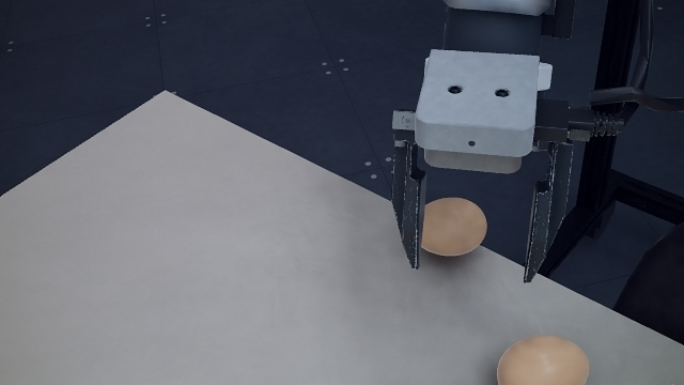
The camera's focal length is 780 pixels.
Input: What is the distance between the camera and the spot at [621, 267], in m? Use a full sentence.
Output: The spot at [621, 267] is at a depth of 1.587 m.
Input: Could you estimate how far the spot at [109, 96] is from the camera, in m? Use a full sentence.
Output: Seen from the camera, the spot at [109, 96] lies at a depth of 2.234 m.
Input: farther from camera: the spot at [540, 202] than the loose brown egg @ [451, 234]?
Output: No.
